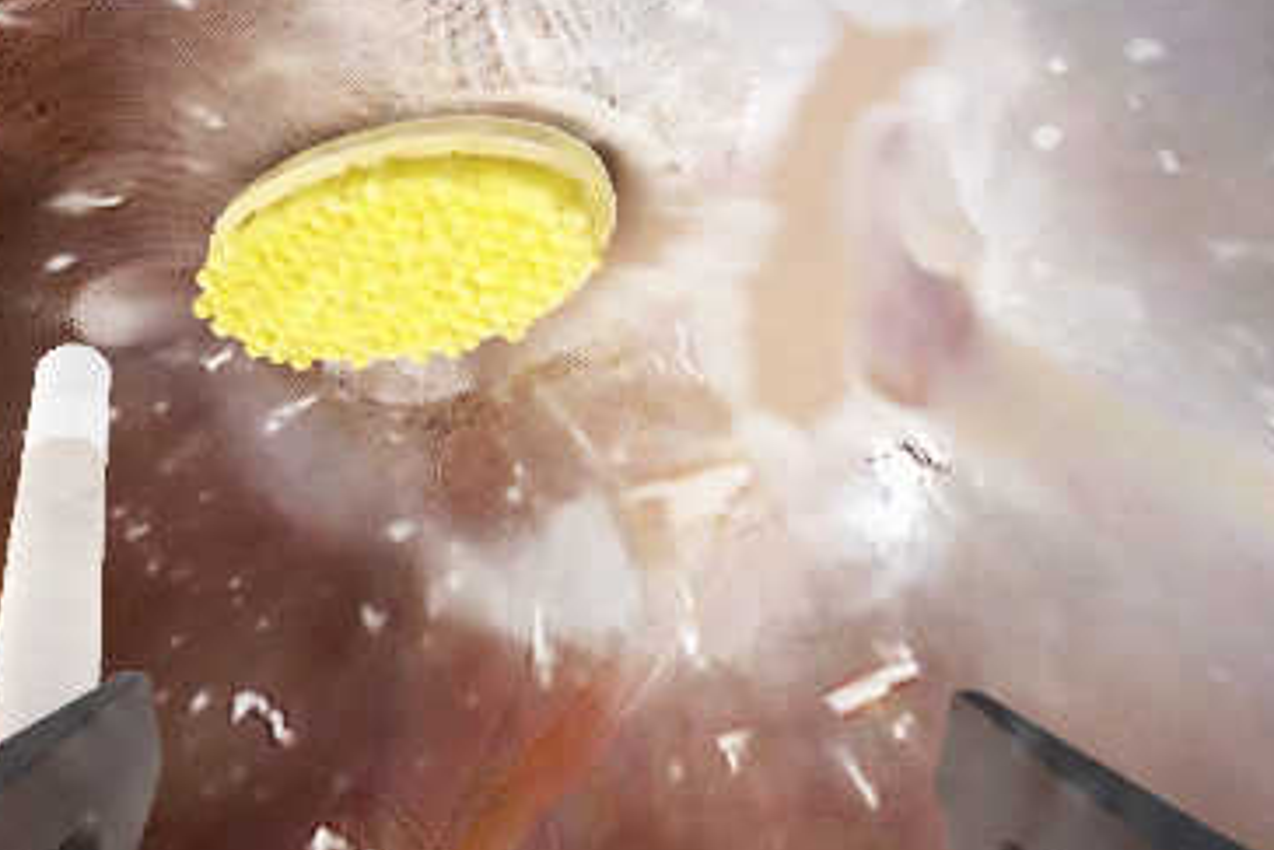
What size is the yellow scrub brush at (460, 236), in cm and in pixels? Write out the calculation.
Physical size ≈ 11.8 cm
Edges: (207, 263), (615, 221)
Size in pixels = √((615 − 207)² + (263 − 221)²) = 410 px
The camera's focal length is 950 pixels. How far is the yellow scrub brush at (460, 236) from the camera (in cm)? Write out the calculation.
Distance = focal length × physical size / size in pixels = 950 × 11.8 / 410 = 27.3 cm
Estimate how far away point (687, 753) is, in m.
0.34
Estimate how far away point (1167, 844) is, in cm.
7.3
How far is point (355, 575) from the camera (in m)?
0.36
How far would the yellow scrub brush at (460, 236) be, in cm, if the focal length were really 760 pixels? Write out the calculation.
Distance = focal length × physical size / size in pixels = 760 × 11.8 / 410 = 21.9 cm
